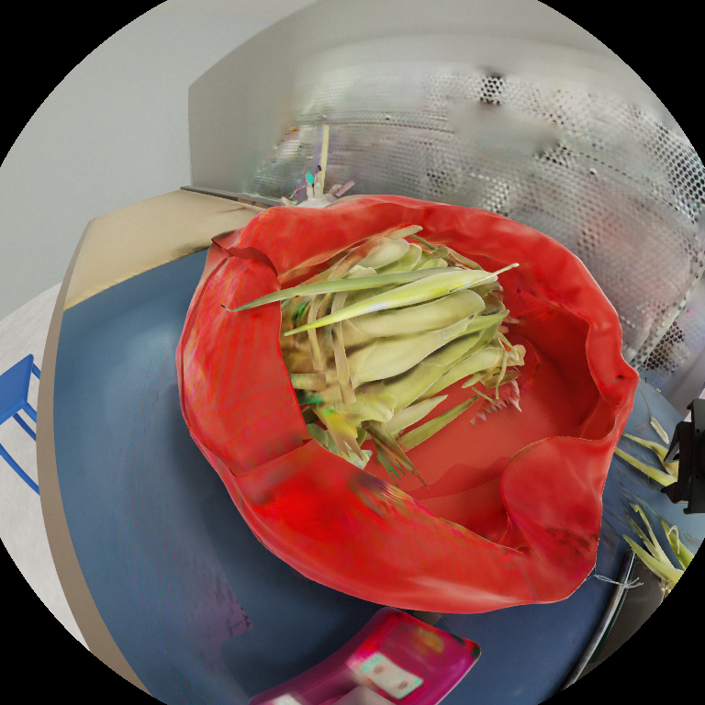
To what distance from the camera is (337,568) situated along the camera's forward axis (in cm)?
5.6

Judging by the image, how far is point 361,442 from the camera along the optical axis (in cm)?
17.1

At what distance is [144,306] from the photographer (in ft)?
0.947

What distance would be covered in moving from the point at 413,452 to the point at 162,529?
180 mm

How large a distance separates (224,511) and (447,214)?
330mm

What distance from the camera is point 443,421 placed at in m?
0.196

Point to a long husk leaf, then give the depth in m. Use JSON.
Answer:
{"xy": [309, 288], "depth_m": 0.145}

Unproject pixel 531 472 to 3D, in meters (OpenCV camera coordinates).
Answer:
(0.113, 0.076, 0.136)

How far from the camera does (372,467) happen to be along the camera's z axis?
17.2cm

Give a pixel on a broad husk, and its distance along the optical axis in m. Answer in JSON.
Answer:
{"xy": [376, 320], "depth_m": 0.163}

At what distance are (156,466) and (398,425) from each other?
18.0 centimetres

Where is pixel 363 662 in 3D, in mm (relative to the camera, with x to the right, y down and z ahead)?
(5, 133, 63)

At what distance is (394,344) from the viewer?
0.531 feet

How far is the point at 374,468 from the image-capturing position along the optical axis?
172 millimetres

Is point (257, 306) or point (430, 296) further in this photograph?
point (430, 296)

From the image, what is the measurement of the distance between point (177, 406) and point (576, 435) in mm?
350

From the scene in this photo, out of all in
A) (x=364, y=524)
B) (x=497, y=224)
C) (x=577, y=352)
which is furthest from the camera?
(x=497, y=224)

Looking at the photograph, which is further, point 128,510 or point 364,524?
point 128,510

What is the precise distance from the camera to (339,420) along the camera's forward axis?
147 millimetres
